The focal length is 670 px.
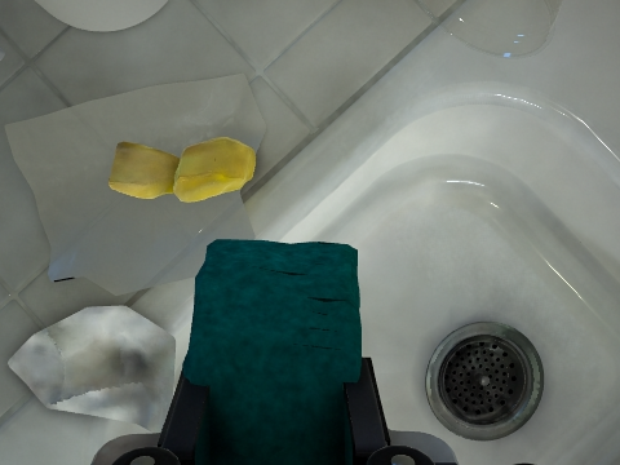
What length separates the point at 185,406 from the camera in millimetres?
131

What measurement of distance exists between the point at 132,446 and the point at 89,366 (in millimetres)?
332

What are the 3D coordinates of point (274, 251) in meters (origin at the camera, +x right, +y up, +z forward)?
(-0.009, -0.005, 0.169)

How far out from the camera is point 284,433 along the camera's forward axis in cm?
13.6

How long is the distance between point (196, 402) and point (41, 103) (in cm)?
37.6

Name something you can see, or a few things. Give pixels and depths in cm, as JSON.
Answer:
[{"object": "sink strainer", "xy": [494, 377], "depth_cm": 66.8}, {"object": "crumpled white sheet", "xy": [66, 367], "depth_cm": 42.5}, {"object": "green scrubber", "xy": [293, 349], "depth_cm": 14.3}]

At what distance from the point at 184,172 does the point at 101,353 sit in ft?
0.435

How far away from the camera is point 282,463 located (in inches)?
5.32

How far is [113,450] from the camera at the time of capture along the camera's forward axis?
12.2 cm

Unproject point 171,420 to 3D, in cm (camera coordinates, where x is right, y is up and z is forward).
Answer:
(-2.6, -3.6, 12.7)

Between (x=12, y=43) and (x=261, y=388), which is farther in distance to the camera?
(x=12, y=43)

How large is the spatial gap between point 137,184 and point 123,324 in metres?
0.092

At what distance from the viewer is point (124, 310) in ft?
1.388

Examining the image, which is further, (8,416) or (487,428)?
(487,428)

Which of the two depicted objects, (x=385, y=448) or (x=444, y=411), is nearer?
(x=385, y=448)

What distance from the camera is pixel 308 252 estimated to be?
16.9 cm

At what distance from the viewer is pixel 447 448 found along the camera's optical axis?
0.405 feet

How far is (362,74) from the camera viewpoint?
1.487 ft
